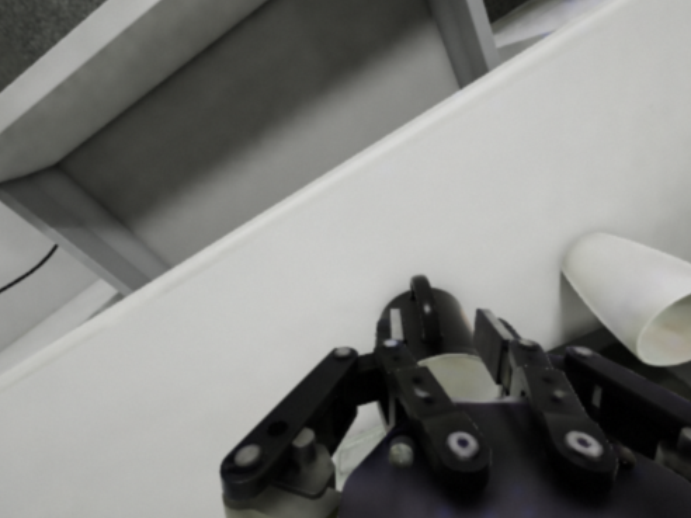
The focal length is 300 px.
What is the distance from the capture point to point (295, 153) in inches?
16.37

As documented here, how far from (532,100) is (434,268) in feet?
0.49

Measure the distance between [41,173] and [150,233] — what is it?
12.4 centimetres

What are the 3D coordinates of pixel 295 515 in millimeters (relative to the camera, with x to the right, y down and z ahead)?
(-10, 55, 65)

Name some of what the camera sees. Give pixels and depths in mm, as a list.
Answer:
- white cup [660, 298]: 162 mm

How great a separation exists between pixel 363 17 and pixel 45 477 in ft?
2.20

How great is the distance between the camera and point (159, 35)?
0.29 meters

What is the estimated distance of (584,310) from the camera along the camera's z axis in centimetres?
28.7

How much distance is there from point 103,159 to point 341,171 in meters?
0.36

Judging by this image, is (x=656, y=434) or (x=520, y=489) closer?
(x=520, y=489)

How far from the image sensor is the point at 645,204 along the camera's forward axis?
231 millimetres

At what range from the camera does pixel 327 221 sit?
0.25 meters

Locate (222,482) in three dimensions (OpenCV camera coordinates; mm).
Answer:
(-25, 48, 68)

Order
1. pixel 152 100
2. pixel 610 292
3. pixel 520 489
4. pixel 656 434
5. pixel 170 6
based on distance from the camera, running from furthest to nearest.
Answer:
pixel 152 100 > pixel 170 6 > pixel 610 292 > pixel 656 434 > pixel 520 489

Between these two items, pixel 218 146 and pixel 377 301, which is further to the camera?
pixel 218 146

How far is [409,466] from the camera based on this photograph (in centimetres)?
6.4

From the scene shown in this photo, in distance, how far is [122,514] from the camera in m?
0.48

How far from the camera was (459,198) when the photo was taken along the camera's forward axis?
0.24 m
